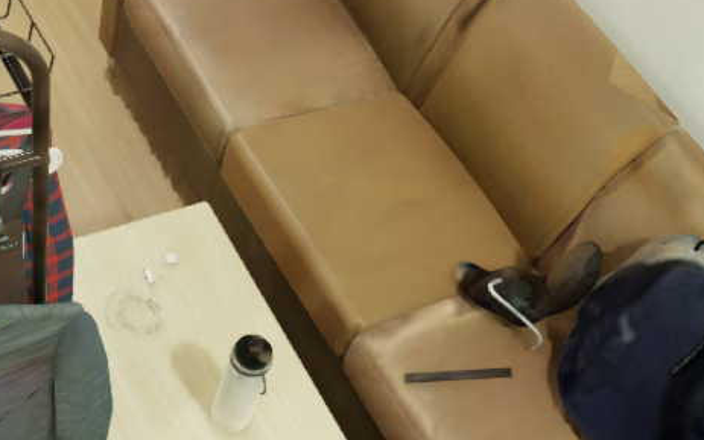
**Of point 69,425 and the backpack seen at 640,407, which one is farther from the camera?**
backpack seen at 640,407

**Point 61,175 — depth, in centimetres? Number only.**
303

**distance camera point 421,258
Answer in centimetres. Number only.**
258

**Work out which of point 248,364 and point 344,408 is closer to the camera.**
point 248,364

